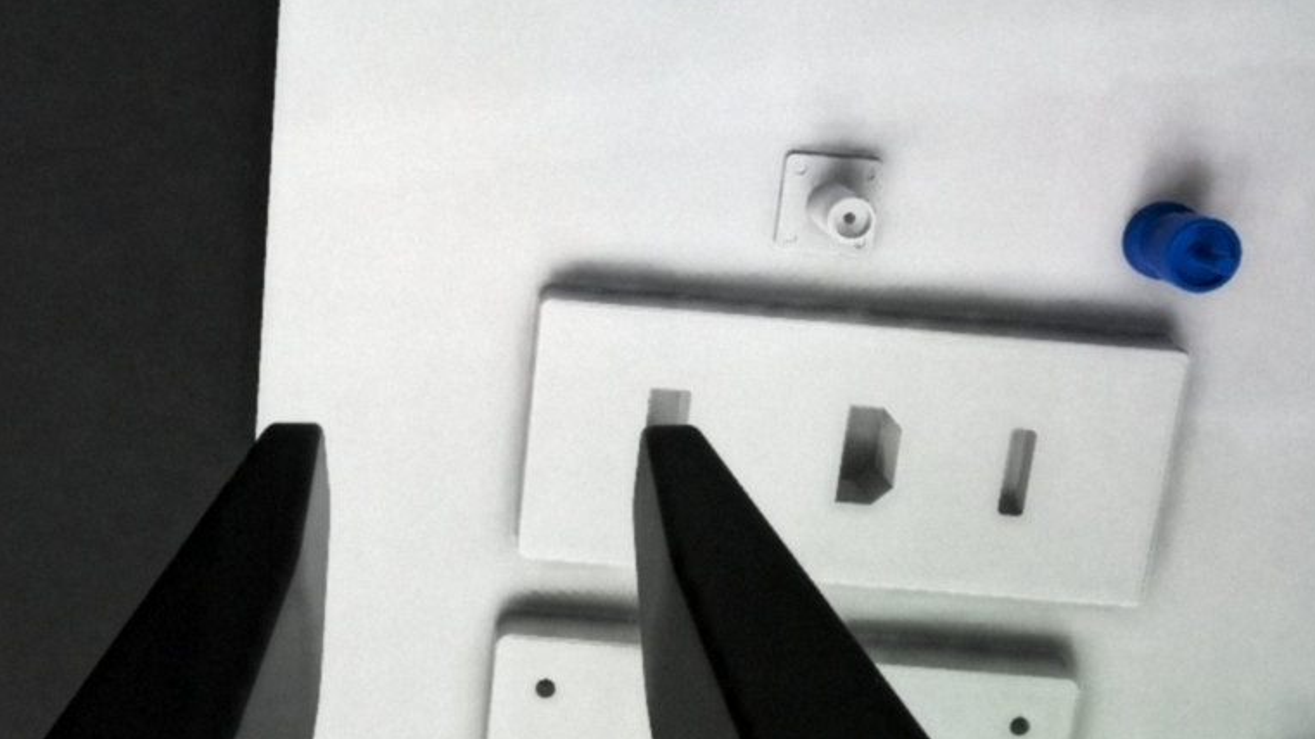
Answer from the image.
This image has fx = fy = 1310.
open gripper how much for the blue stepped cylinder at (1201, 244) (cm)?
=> 1.3 centimeters
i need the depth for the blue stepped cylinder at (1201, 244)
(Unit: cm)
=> 22.3 centimeters
